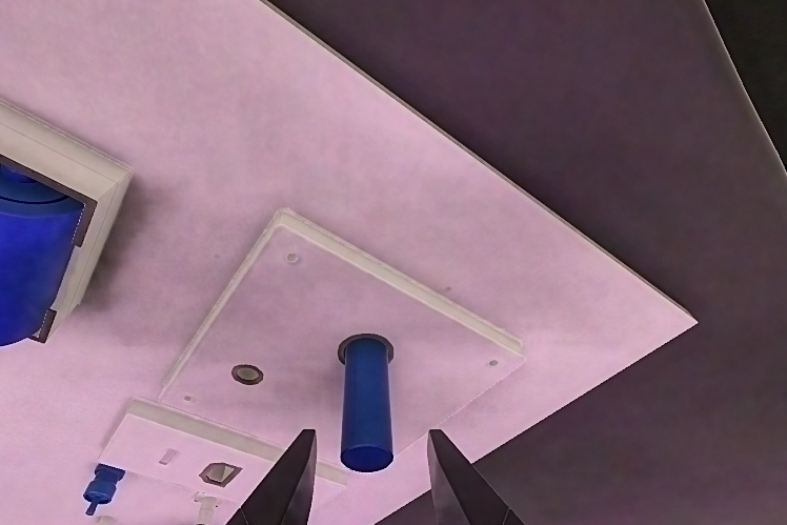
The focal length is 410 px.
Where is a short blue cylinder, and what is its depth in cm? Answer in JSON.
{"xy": [374, 442], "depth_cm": 12.0}
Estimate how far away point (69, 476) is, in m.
0.227
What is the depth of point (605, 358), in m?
0.173
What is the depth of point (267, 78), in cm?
10.9
